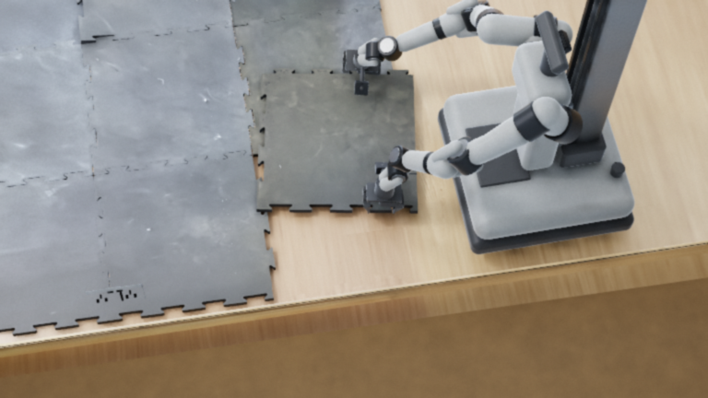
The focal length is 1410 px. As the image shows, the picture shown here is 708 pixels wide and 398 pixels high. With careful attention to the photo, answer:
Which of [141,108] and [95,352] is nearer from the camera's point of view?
[95,352]

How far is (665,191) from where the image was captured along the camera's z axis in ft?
13.995

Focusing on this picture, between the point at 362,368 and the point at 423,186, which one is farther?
the point at 423,186

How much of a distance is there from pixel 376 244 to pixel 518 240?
420 mm

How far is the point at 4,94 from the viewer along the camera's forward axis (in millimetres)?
4353

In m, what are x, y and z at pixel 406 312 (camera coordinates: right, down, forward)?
(0.150, 0.328, 4.054)

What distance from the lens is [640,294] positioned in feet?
13.450

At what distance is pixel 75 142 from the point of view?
4.277m

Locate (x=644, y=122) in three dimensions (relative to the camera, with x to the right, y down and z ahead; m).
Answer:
(0.906, -0.237, 4.379)

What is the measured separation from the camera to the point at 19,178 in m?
4.214

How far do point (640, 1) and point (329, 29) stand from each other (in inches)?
52.08

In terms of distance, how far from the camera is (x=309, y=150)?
13.987ft

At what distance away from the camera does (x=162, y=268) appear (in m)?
4.083

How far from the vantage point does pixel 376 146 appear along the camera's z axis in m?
4.275

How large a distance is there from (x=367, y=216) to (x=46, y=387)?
1051 mm

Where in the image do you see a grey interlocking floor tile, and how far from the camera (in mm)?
(162, 100), 4355 mm

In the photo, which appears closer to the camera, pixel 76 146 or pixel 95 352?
pixel 95 352

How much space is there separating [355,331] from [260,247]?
1.242 feet
